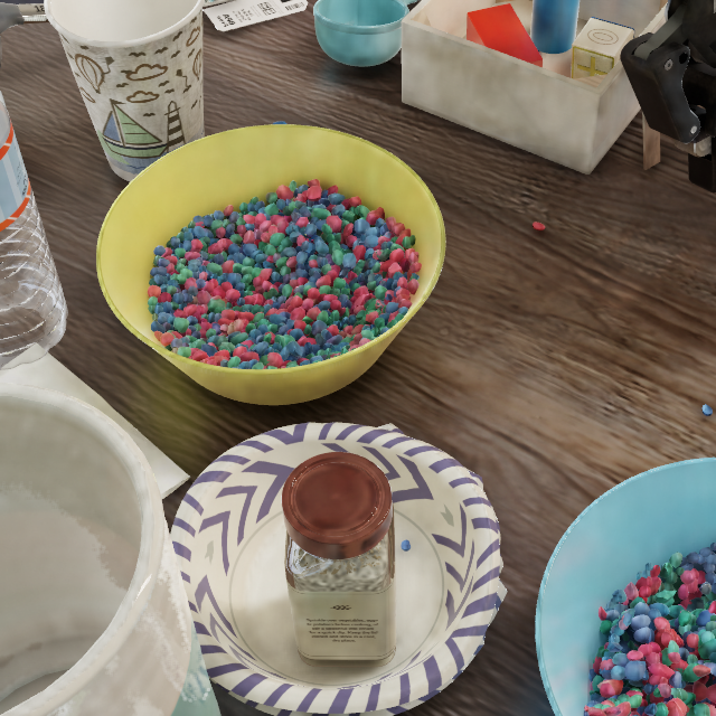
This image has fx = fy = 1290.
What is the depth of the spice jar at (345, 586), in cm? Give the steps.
Real size: about 4.4 cm
Opposite edges: (287, 588), (396, 585)
Size in pixels = sqrt((396 - 287)^2 + (588 - 585)^2) = 109 px
Depth = focal length * real size / size in pixels = 1290 * 4.4 / 109 = 52.1 cm
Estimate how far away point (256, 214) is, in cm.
72.0
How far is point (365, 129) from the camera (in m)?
0.806
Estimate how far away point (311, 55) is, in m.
0.854
